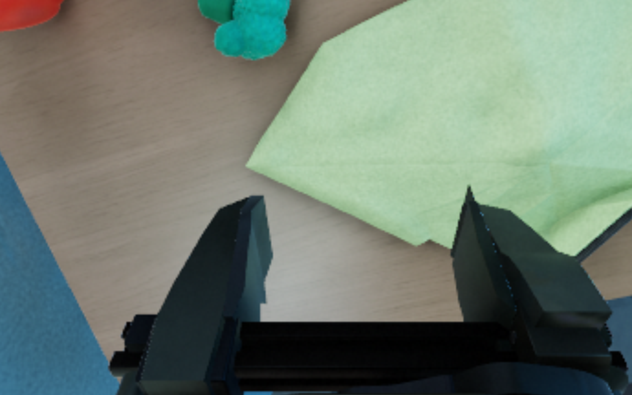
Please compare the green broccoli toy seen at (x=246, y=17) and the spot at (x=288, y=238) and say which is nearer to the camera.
green broccoli toy seen at (x=246, y=17)
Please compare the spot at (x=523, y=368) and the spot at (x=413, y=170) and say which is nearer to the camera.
spot at (x=523, y=368)
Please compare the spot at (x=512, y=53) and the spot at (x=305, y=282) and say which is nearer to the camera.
spot at (x=512, y=53)
